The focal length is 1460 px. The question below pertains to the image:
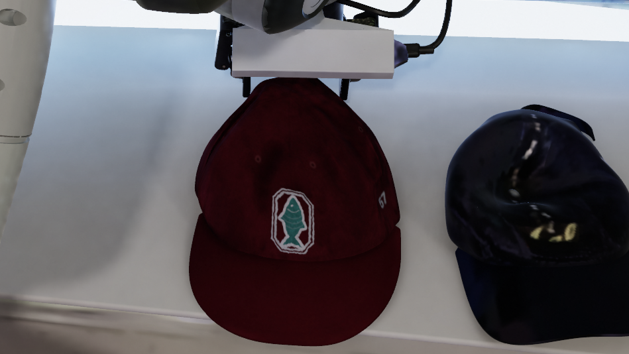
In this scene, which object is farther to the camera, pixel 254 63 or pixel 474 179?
pixel 474 179

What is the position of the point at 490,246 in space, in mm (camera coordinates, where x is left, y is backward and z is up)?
(-151, -1252, -59)

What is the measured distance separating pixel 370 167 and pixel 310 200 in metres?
0.08

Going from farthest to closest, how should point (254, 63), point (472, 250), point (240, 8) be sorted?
point (472, 250) > point (254, 63) > point (240, 8)

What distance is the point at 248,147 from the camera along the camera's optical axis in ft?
4.17

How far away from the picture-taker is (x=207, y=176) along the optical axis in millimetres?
1279

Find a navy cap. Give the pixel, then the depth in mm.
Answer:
(537,211), 1284 mm

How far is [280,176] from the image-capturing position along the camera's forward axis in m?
1.27

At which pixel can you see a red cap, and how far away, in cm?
[300,264], 125.9 cm

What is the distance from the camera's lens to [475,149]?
1.31m

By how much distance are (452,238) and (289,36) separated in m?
0.25

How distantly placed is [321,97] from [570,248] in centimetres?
26.3

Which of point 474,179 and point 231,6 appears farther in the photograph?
point 474,179

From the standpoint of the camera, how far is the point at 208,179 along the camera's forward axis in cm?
127.8

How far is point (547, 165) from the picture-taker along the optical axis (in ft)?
4.40

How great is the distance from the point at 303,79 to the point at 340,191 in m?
0.13

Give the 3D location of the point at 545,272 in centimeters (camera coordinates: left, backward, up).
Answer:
(-19.6, -123.8, -8.1)

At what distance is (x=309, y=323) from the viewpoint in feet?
4.05

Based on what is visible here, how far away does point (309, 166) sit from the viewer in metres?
1.27
